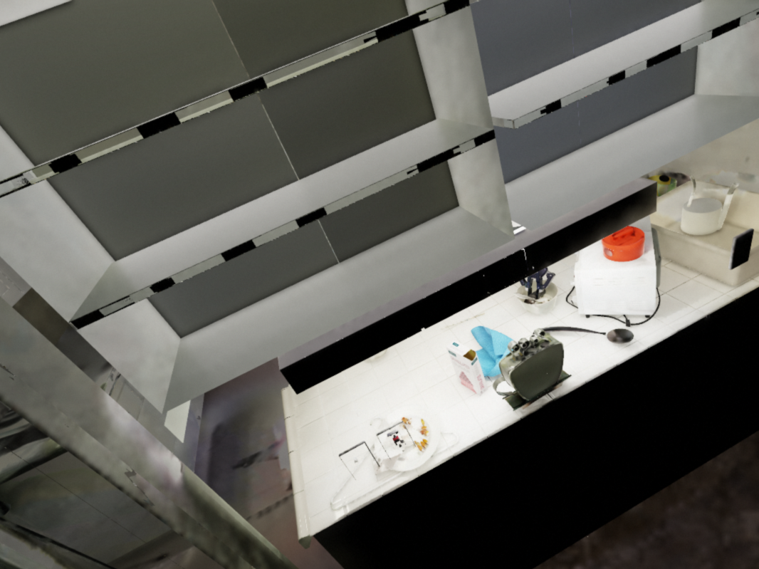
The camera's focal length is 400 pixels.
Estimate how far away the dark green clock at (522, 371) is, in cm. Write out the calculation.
Actual size ≈ 22.6 cm
Opposite edges: (494, 389), (563, 346)
Apparent size = √((563 - 494)² + (389 - 346)²) = 81 px
Distance from the camera = focal length × actual size / apparent size = 400 × 22.6 / 81 = 111.6 cm
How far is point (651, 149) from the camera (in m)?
1.017
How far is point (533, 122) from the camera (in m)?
1.078
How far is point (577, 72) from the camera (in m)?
0.888
